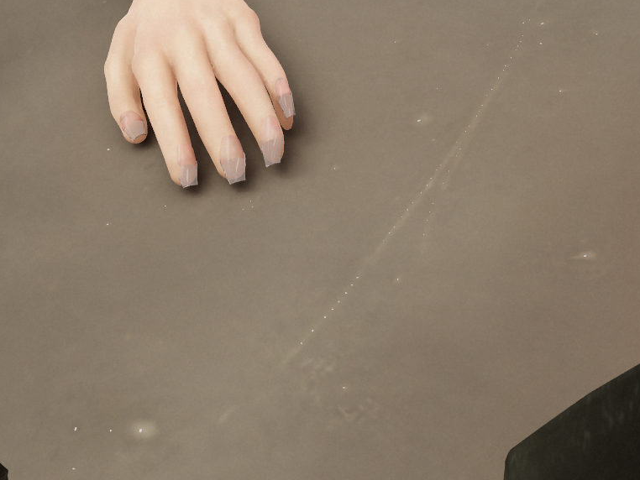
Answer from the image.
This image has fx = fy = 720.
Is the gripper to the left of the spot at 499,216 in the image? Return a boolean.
True
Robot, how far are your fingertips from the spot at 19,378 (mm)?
221
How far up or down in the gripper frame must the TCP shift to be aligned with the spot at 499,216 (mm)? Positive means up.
-25
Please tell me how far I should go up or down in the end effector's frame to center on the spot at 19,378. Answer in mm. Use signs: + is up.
-79
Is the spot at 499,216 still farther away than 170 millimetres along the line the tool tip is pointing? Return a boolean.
True
